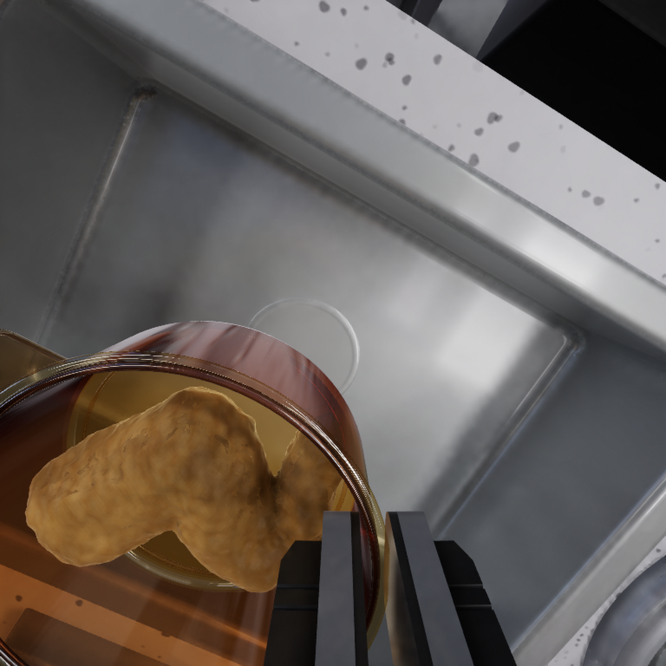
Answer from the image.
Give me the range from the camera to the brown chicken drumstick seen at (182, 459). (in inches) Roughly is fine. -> 4
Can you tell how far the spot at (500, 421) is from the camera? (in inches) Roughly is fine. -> 9
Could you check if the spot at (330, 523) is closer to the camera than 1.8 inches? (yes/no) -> No.
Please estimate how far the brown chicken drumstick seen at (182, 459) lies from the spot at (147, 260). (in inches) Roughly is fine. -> 5
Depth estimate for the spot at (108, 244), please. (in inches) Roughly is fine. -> 8
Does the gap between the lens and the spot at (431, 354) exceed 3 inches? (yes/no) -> Yes.
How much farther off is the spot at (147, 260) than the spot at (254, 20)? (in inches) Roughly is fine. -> 3
